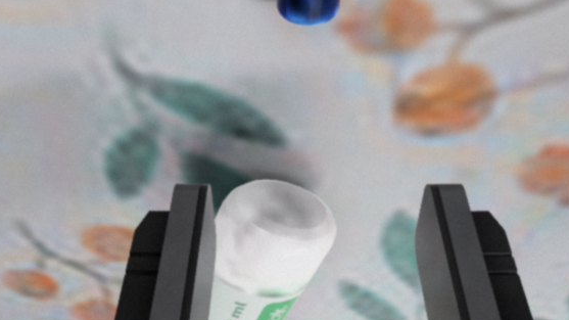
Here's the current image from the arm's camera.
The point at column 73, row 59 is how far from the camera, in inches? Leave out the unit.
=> 7.4
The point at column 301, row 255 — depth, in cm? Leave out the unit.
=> 20.4
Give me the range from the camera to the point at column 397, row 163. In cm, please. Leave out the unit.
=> 21.5
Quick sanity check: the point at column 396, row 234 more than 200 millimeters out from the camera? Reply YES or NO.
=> YES
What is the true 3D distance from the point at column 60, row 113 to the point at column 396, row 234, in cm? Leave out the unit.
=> 11.9
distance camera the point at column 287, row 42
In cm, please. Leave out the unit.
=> 18.4
